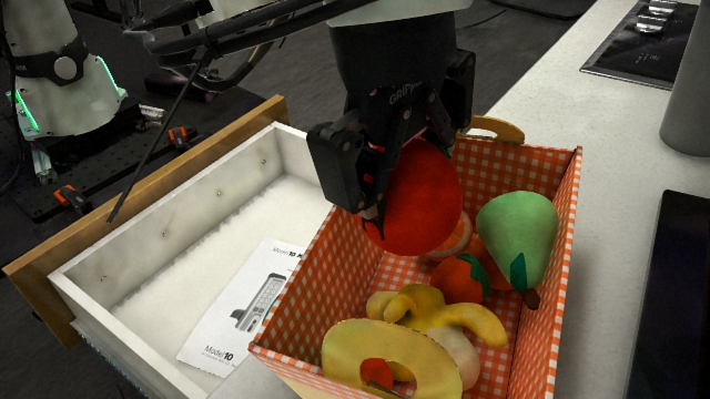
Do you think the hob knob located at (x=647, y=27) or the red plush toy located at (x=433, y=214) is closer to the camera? the red plush toy
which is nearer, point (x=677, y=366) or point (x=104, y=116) point (x=677, y=366)
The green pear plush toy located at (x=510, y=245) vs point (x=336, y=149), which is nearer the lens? point (x=336, y=149)
